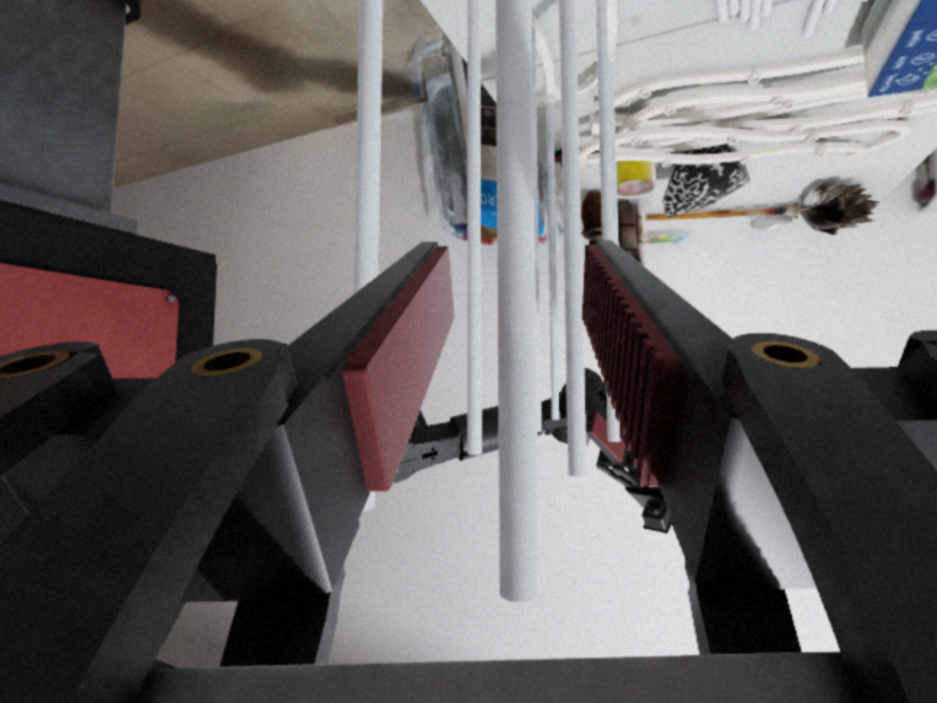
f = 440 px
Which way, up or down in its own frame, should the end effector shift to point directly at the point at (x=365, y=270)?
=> down
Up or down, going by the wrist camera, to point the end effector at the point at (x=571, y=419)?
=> down
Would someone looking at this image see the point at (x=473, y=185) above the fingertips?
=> yes
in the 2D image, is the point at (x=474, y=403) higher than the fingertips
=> no
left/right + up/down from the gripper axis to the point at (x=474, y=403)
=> 3.7 centimeters to the left, 15.3 centimeters down
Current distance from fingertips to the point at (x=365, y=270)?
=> ~11.6 centimeters
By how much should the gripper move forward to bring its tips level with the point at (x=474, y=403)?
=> ~17.7 centimeters
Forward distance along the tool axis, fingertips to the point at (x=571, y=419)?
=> ~10.4 centimeters
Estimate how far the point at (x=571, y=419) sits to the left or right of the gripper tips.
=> 3.1 centimeters to the right
